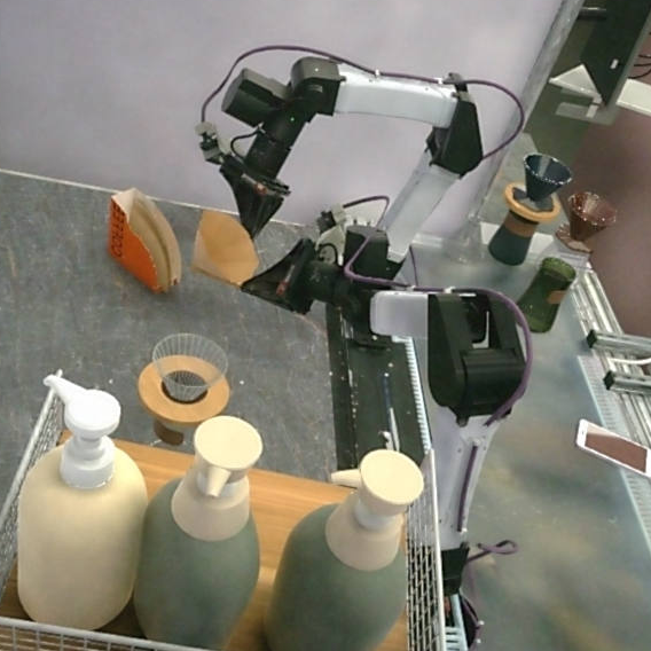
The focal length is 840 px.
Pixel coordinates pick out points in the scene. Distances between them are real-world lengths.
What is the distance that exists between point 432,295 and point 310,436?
0.460 meters

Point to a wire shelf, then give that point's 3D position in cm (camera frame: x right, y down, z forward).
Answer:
(42, 646), at (-18.6, 21.2, 55.1)

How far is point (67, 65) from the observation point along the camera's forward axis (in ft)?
5.029

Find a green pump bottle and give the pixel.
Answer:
(196,586)

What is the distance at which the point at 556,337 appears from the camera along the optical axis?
164.3 centimetres

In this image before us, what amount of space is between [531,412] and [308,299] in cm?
48.0

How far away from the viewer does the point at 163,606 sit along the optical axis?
1.702 ft

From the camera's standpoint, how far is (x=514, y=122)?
1644mm

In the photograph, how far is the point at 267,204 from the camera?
1.267 metres

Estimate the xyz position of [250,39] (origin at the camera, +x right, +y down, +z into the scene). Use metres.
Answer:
(-0.135, -0.515, 1.519)

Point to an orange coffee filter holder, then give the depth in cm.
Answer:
[133,227], 143.9 cm

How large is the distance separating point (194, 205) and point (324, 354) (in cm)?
48.8

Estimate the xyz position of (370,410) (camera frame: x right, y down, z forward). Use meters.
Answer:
(0.074, 0.140, 1.369)

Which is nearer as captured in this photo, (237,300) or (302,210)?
(237,300)

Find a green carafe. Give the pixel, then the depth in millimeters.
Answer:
(539, 315), 1605 millimeters

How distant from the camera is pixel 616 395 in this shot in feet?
5.109

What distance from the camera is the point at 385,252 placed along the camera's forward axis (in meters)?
1.147

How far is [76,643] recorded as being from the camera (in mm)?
558

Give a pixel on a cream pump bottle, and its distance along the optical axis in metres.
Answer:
[99, 516], 0.492 metres

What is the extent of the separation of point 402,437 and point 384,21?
29.36 inches

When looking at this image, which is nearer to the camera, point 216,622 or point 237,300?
point 216,622

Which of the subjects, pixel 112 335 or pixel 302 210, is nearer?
pixel 112 335

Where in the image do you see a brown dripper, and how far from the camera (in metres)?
(582,238), 1.722 metres
